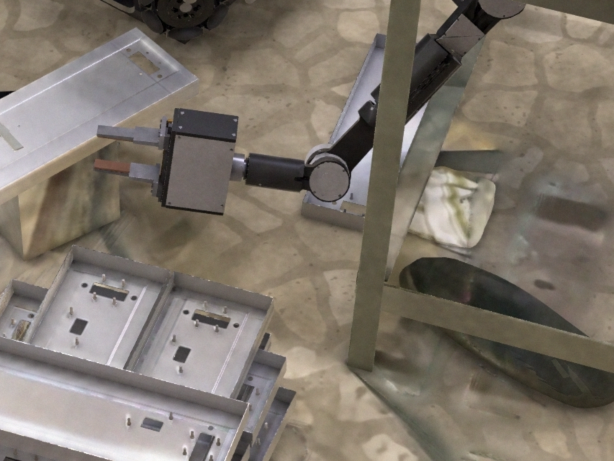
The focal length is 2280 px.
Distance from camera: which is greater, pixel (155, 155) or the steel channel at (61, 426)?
Pixel (155, 155) is further.
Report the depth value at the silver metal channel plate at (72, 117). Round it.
Estimated at 3.0 metres.
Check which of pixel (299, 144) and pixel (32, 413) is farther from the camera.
Probably pixel (299, 144).
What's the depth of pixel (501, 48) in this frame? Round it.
The depth is 3.5 metres.
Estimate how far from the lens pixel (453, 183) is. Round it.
3.2 metres from the camera.
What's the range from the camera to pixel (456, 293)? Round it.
Its depth is about 3.1 metres.
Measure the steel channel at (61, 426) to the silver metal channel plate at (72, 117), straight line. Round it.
That's roughly 0.5 metres.
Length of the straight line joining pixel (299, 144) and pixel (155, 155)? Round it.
Just about 0.2 metres.
